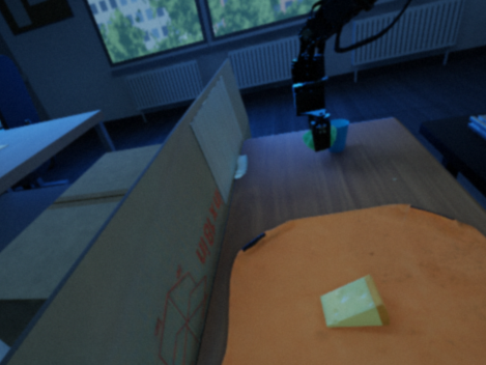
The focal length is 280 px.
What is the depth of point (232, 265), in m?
0.379
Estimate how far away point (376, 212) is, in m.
0.394
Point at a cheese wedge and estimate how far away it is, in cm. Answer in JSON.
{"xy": [341, 312], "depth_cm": 27.6}
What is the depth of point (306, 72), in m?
0.440
